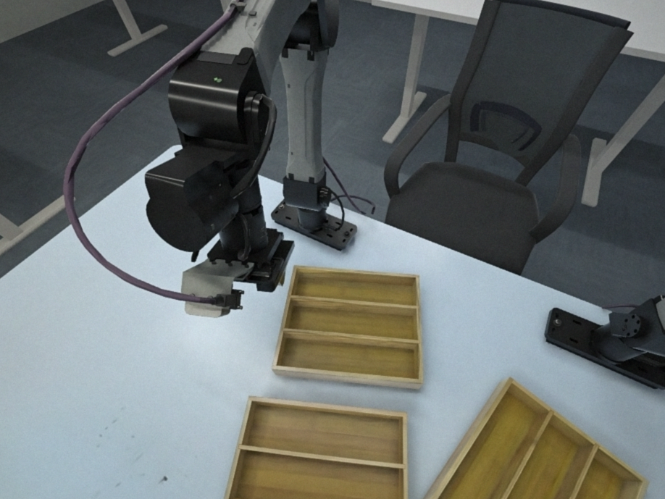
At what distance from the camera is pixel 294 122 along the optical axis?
0.523m

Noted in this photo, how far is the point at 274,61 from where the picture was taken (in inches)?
14.14

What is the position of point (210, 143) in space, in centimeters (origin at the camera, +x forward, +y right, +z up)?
(32.4, -12.2, 10.4)

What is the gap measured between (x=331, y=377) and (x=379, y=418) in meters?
0.103

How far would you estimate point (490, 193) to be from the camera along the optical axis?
1158 mm

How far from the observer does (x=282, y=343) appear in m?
0.537

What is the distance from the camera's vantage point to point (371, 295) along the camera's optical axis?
2.010 feet

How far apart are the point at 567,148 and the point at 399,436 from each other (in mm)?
1079

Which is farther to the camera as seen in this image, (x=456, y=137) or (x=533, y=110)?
(x=456, y=137)

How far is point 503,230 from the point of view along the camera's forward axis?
3.383 ft

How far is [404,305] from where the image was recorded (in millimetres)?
558

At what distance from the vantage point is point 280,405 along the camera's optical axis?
1.557ft

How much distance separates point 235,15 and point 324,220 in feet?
1.338

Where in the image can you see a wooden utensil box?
(358, 319)

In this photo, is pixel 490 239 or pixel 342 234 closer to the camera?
pixel 342 234

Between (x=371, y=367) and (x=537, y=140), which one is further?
(x=537, y=140)

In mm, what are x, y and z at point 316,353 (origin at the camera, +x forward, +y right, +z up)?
(544, -29, -192)

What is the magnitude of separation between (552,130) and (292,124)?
0.981 m
